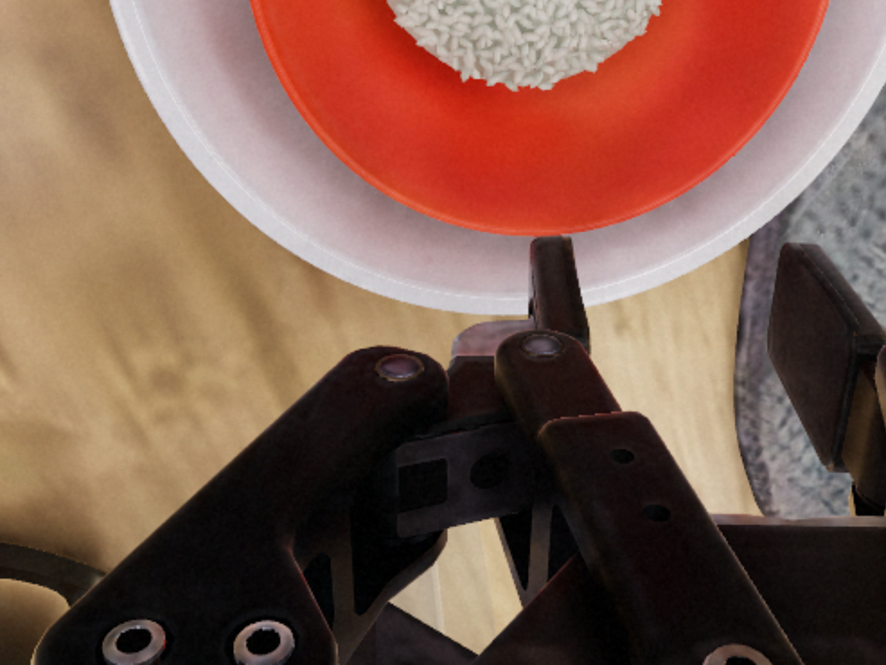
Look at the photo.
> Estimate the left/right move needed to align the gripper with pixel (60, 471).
From here, 15.1 cm to the left.
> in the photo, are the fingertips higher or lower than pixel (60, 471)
In the photo, the fingertips appear higher than pixel (60, 471).
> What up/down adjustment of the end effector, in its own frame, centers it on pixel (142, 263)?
It's 2.7 cm down in the gripper's frame.
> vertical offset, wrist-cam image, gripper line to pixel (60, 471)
It's 8.9 cm down.
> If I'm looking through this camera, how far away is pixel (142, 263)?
Somewhere near 24.8 cm.
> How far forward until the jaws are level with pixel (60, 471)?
6.8 cm along the approach axis.
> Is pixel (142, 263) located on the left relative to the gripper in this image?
yes
